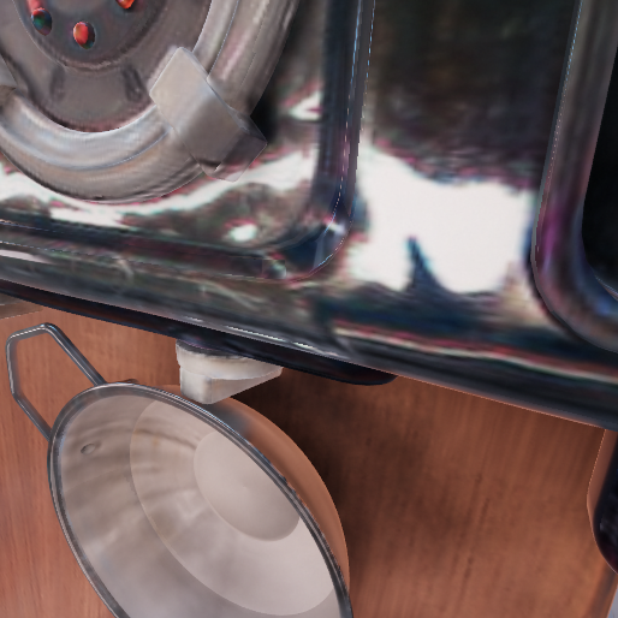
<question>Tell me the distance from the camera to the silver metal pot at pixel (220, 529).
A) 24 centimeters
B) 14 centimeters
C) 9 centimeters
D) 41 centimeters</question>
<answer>B</answer>
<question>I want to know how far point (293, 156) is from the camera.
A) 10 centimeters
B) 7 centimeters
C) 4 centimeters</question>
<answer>B</answer>
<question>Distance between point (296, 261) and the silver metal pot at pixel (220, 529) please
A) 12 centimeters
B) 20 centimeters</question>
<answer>A</answer>
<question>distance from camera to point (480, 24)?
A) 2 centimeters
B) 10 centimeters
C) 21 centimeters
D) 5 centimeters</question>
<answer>D</answer>
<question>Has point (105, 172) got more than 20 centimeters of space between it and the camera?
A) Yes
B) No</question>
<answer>B</answer>
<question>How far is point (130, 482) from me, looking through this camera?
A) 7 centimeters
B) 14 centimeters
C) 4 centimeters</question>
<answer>B</answer>
